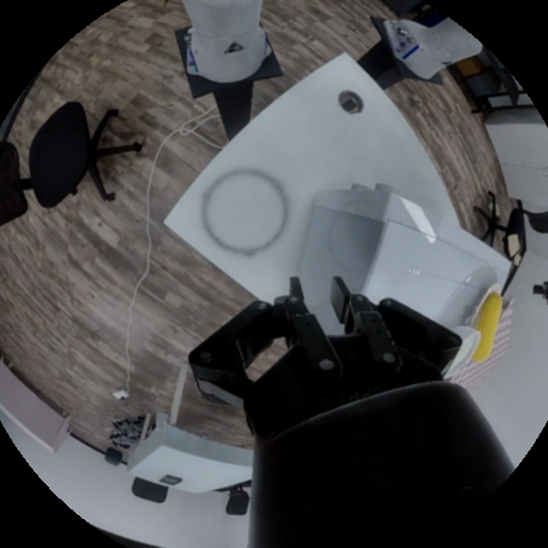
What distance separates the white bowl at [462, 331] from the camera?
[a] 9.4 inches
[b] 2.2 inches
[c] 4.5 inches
[a] 9.4 inches
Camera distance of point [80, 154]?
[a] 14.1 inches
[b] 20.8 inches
[b] 20.8 inches
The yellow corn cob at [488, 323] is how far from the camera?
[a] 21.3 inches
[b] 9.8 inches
[b] 9.8 inches
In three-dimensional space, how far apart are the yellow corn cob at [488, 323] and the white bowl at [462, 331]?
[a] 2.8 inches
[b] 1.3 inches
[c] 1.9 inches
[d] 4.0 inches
[d] 4.0 inches
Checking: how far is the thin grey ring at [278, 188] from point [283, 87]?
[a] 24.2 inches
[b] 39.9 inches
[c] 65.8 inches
[b] 39.9 inches
